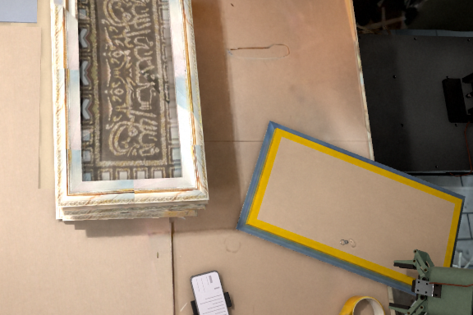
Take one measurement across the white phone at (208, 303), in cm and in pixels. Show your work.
Actual span ~ 8.7 cm
Edges: (191, 305), (231, 302)
Span in the image = sqrt((231 - 191)**2 + (305 - 302)**2) = 40 px
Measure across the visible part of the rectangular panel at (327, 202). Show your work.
Actual span ~ 51.9 cm
Edges: (252, 174), (455, 250)
Span in the image = sqrt((455 - 252)**2 + (250 - 174)**2) = 217 px
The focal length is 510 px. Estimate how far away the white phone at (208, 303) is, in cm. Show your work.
Depth = focal length * actual span / span in the image = 510 * 8.7 / 40 = 110.9 cm
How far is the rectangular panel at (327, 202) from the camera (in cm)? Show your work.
Depth = focal length * actual span / span in the image = 510 * 51.9 / 217 = 122.0 cm
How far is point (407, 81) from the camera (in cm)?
190.0
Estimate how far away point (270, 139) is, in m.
1.231
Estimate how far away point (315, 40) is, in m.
1.326
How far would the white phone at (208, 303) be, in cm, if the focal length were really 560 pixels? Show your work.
Depth = focal length * actual span / span in the image = 560 * 8.7 / 40 = 121.8 cm
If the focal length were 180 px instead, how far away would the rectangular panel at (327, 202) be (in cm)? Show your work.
Depth = focal length * actual span / span in the image = 180 * 51.9 / 217 = 43.1 cm
